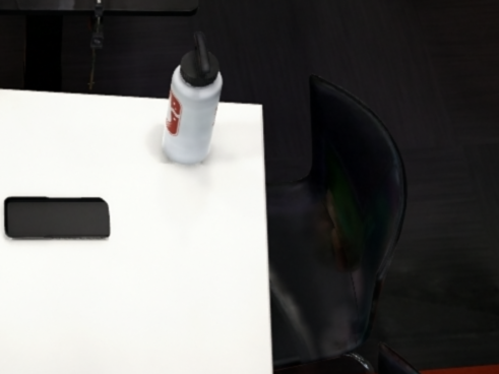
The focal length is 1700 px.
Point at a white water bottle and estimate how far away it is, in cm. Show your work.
Position in the image: (184, 137)
Opposite edges: (166, 112), (215, 120)
Size in the image = sqrt((215 - 166)^2 + (120 - 112)^2) = 50 px
True size ≈ 9.0 cm
Distance = focal length * true size / size in the image = 1700 * 9.0 / 50 = 306.0 cm
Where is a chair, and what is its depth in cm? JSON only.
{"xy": [316, 283], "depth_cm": 337.0}
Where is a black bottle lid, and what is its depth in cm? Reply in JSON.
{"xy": [194, 72], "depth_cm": 300.7}
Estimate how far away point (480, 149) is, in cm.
416.9
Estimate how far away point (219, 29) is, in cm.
434.8
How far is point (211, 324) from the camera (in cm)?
298.9
